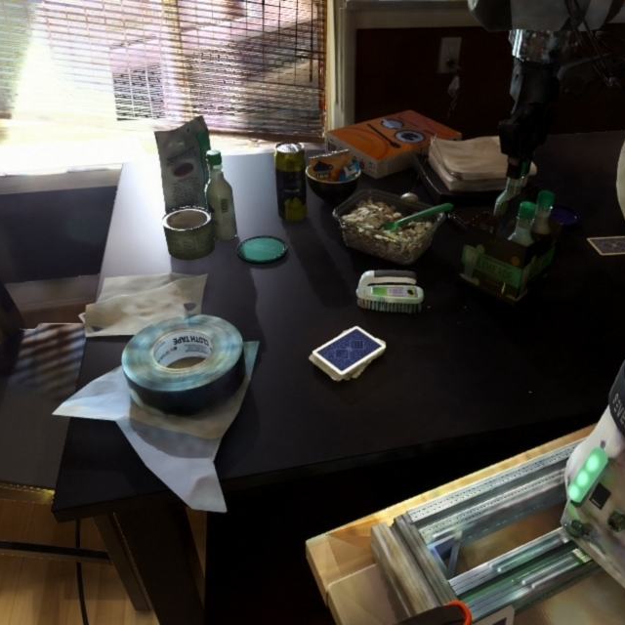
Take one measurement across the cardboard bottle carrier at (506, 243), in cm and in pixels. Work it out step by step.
True span ≈ 15.5 cm
Edges: (486, 211), (534, 289)
Span in the image = √((534 − 486)² + (289 − 211)²) = 92 px
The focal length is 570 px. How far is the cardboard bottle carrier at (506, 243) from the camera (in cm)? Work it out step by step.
Depth = focal length × true span / span in the image = 570 × 15.5 / 92 = 96.0 cm
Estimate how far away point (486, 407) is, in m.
0.756
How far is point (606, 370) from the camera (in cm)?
82.3
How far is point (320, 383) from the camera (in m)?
0.780
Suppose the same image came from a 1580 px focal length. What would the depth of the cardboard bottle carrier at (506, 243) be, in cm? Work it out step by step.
Depth = focal length × true span / span in the image = 1580 × 15.5 / 92 = 266.2 cm
